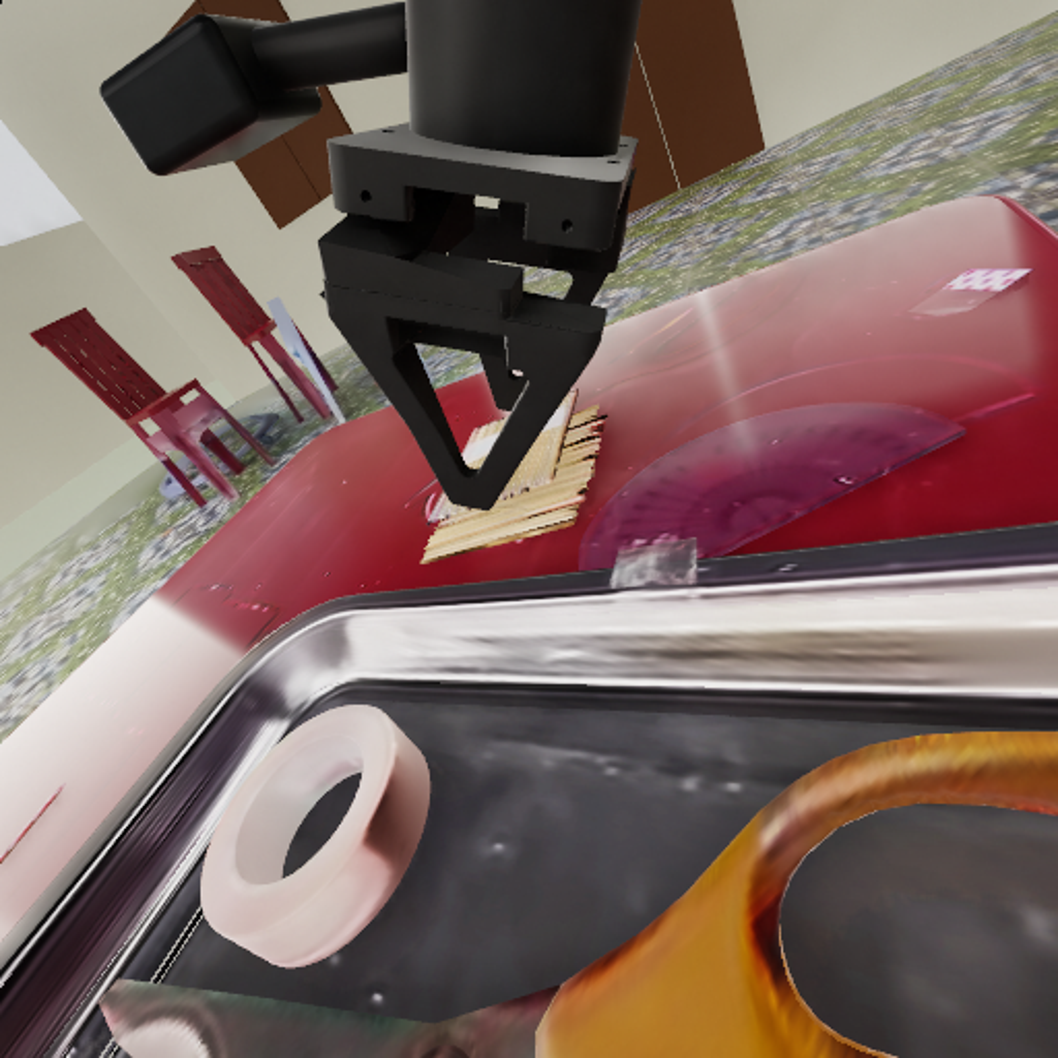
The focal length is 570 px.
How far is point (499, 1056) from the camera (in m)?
0.08
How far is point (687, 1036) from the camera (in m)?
0.06
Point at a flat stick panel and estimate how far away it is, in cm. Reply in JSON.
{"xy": [563, 517], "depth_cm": 19.1}
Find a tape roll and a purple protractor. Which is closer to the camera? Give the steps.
Tape roll: pixel (306, 935), depth ≈ 10.5 cm
Purple protractor: pixel (751, 484), depth ≈ 15.9 cm
Depths: 10.5 < 15.9
Closer: tape roll
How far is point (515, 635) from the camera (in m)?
0.14
